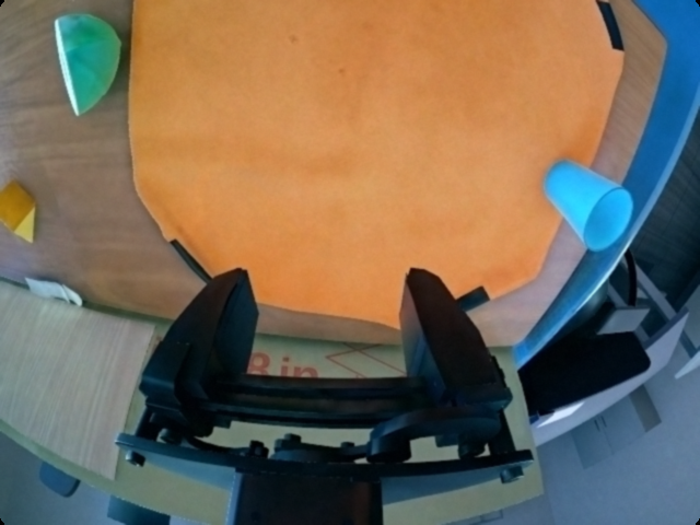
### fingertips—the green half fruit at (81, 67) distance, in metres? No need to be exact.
0.15 m

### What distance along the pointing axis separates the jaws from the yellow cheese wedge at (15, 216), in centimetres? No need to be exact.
5 cm

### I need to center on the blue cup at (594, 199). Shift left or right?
right

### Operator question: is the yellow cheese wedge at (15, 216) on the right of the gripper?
no

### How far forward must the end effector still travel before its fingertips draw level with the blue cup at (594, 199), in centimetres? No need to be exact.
4 cm

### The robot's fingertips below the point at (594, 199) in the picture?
yes

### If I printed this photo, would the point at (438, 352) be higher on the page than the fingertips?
no

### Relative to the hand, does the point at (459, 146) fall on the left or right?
right

